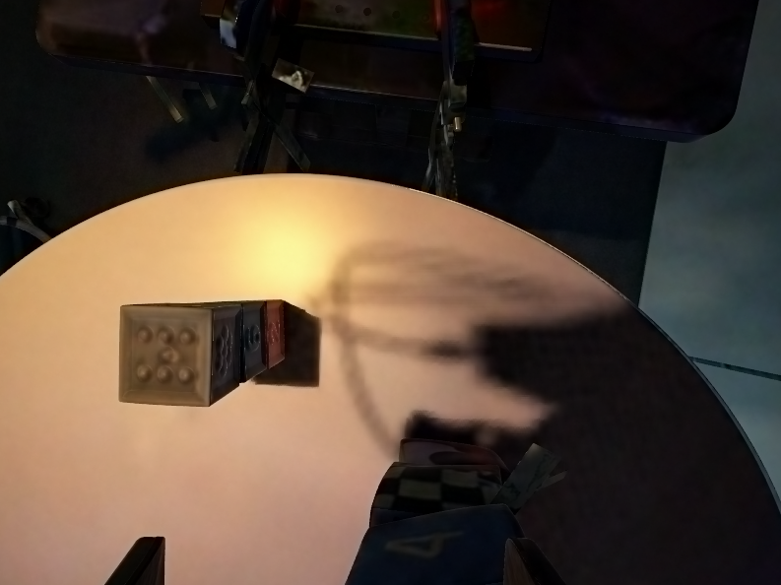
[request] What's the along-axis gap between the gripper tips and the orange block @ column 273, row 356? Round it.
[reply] 25cm
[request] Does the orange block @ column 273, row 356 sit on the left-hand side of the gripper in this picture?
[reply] Yes
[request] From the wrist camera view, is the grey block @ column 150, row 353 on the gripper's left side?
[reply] Yes
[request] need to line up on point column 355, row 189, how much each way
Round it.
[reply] Right: 2cm, up: 14cm
